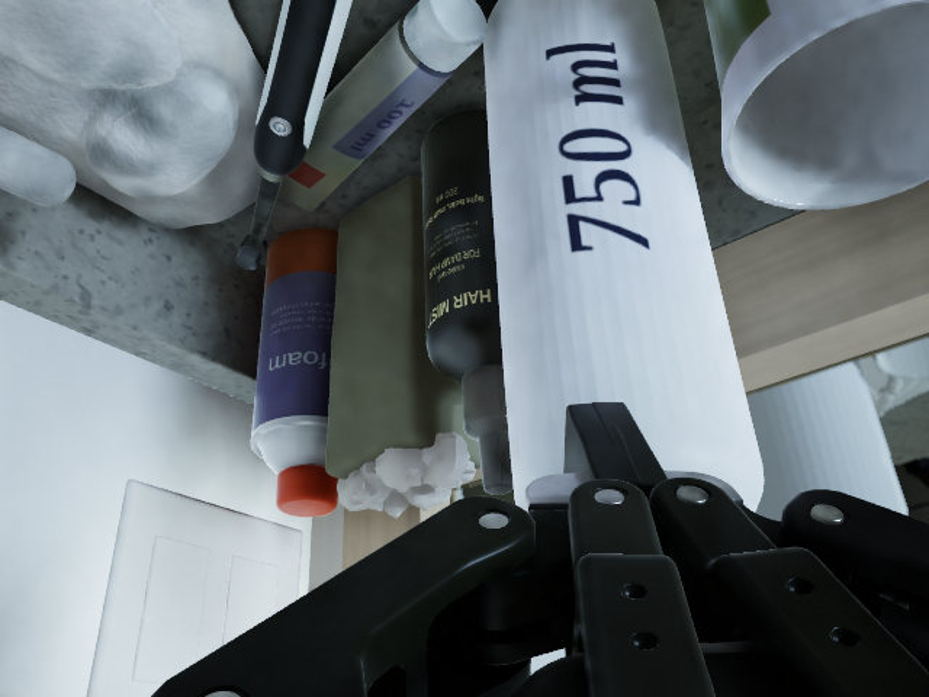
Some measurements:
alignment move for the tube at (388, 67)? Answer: The move is 48 mm left and 71 mm up.
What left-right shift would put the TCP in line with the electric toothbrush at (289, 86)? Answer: It comes to 88 mm left.
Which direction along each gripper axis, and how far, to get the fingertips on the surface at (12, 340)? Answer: Measured from the fingertips in the end effector's frame, the surface at (12, 340) lies 222 mm left, 47 mm down and 218 mm forward.
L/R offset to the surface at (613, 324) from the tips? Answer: Probably 19 mm right.
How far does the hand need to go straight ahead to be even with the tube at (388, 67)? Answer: Looks like 208 mm.
